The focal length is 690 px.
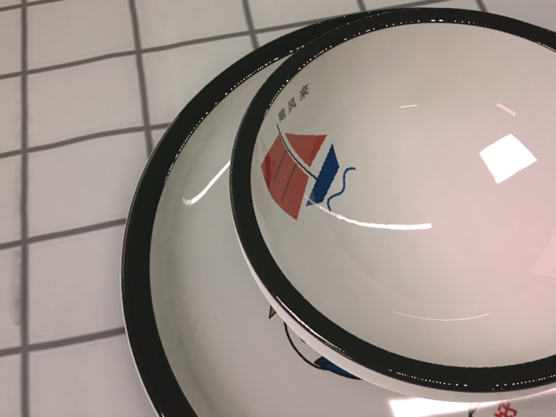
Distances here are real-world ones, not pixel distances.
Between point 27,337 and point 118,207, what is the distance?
54 mm

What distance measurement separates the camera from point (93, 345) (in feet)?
0.712

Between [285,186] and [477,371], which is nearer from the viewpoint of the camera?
[477,371]

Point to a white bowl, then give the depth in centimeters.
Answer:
[426, 172], 22.1 centimeters

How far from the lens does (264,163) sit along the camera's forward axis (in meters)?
0.191

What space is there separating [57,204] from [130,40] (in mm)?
80

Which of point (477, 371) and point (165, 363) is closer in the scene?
point (477, 371)

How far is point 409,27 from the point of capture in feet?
0.660

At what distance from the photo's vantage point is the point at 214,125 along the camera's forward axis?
237mm

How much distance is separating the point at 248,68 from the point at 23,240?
0.099 metres

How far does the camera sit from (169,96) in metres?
0.266

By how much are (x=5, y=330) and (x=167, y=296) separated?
5.8cm

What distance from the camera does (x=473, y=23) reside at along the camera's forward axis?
0.199m

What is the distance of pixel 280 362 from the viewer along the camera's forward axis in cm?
20.4

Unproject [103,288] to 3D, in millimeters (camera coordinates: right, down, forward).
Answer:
(-58, 26, 227)

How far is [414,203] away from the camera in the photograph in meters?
0.220

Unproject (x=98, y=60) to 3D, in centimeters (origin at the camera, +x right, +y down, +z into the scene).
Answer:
(-7.3, -6.0, 27.7)

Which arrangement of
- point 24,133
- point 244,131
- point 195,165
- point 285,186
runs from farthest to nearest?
point 24,133, point 195,165, point 285,186, point 244,131
